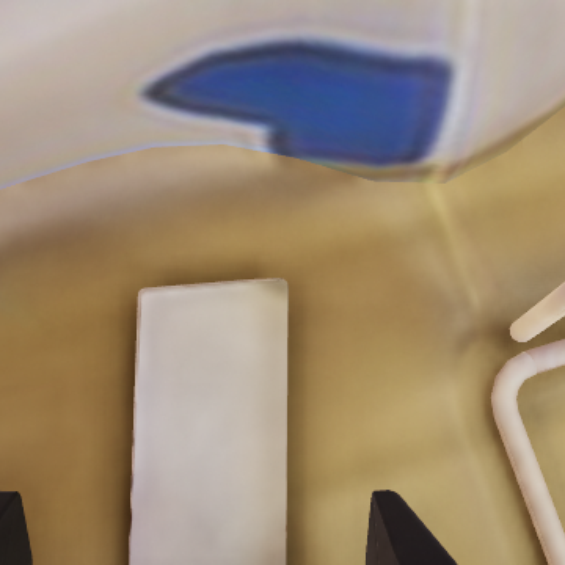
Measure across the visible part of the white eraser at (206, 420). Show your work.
Physical span ≈ 2.4 cm
Edges: (133, 420), (286, 421)
Apparent span = √((286 − 133)² + (421 − 420)²) = 153 px
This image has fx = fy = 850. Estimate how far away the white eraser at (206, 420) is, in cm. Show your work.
Depth = focal length × physical span / apparent span = 850 × 2.4 / 153 = 13.3 cm
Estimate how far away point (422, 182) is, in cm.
15.4
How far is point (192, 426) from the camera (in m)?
0.136
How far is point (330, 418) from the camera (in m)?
0.145
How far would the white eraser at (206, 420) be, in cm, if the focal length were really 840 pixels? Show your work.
Depth = focal length × physical span / apparent span = 840 × 2.4 / 153 = 13.2 cm
